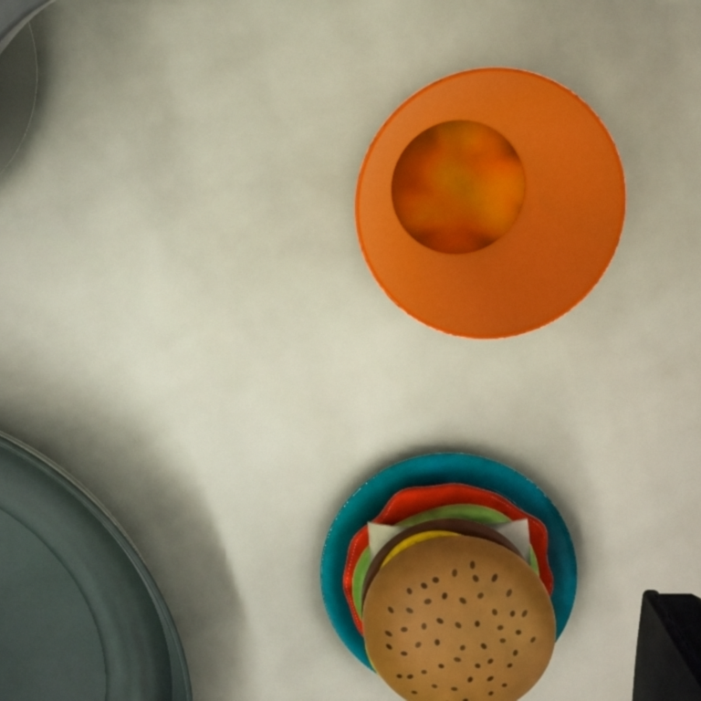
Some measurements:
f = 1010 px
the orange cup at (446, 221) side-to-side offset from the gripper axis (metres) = right 0.049
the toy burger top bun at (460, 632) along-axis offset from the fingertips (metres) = 0.162
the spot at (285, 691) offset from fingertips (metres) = left 0.011, then down 0.178, then forward 0.228
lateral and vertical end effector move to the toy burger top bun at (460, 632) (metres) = right 0.049, then down 0.109
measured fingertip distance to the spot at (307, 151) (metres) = 0.246
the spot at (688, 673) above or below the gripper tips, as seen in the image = below
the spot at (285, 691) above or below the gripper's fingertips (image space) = below
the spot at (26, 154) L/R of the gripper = left
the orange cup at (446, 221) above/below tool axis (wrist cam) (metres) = up 0.016
